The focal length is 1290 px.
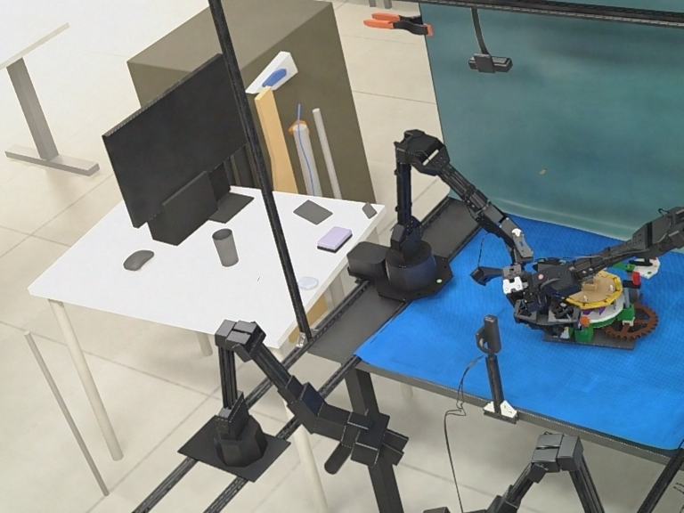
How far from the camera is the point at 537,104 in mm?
3359

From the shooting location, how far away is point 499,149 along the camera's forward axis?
11.569 feet

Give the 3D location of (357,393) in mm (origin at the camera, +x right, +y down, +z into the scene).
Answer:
(41, 360, 3403)

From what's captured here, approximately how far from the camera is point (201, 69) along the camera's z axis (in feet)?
12.501

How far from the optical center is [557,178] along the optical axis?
346.1cm

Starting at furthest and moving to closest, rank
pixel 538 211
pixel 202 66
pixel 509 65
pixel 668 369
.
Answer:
pixel 202 66 → pixel 538 211 → pixel 668 369 → pixel 509 65

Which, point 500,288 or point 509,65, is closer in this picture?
point 509,65

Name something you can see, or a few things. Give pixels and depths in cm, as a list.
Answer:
- lavender block (331, 242): 365.8 cm
- mouse (132, 261): 378.6 cm
- grey cylinder (222, 246): 367.0 cm
- big gear (626, 334): 303.5 cm

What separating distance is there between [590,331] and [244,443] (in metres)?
0.862

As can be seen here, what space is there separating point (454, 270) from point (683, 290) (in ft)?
1.974

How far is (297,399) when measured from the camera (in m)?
2.783

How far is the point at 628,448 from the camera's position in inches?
109.43

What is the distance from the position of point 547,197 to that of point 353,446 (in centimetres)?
105.6

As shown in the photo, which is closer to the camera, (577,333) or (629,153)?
(577,333)

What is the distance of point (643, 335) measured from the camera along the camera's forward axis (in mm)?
3033

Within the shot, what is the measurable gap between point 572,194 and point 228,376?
1163mm

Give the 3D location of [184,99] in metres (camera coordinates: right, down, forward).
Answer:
(-0.460, -0.460, 3.776)

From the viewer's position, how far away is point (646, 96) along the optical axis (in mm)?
3144
